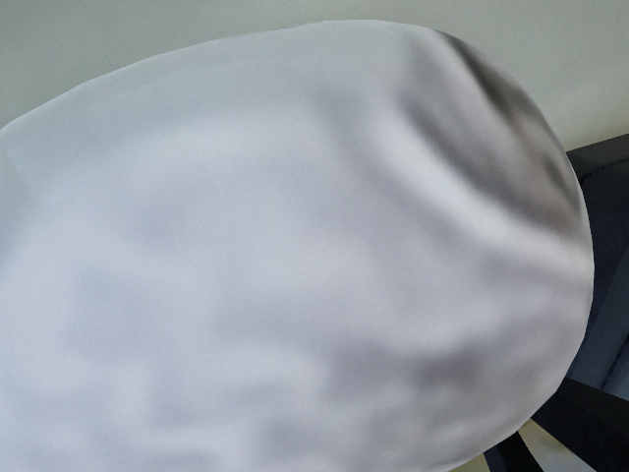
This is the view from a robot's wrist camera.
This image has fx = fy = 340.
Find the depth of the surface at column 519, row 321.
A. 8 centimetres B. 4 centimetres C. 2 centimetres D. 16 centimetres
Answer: B.
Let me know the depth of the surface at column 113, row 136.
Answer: 3 centimetres
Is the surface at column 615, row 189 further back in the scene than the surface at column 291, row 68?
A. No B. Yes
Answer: B.
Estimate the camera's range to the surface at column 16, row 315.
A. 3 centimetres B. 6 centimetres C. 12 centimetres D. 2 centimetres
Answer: A.
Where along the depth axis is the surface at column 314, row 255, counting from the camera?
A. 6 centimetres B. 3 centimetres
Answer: B.
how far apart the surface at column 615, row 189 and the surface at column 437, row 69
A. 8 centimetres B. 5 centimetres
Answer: A.
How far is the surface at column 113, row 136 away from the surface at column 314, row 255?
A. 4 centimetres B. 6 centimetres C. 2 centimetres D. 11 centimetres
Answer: C.
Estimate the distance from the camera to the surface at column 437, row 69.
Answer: 4 centimetres
